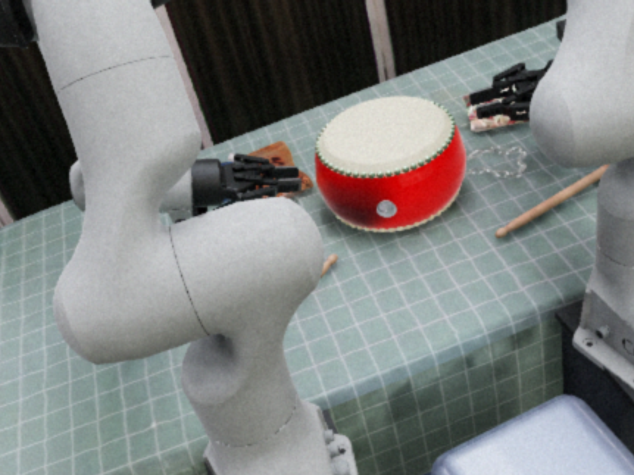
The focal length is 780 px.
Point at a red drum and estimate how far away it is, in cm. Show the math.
Location: (409, 141)
Endpoints: (318, 188), (461, 140)
Span in pixels = sqrt((461 - 318)^2 + (188 - 140)^2) = 151 px
Physical span ≈ 23.2 cm
Depth = focal length * physical span / span in pixels = 780 * 23.2 / 151 = 119.8 cm
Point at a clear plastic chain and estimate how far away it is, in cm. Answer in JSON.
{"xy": [474, 155], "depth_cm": 133.5}
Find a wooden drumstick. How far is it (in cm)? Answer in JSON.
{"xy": [562, 194], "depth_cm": 119.8}
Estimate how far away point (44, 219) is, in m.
1.516
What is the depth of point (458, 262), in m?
1.165
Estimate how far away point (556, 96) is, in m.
0.746
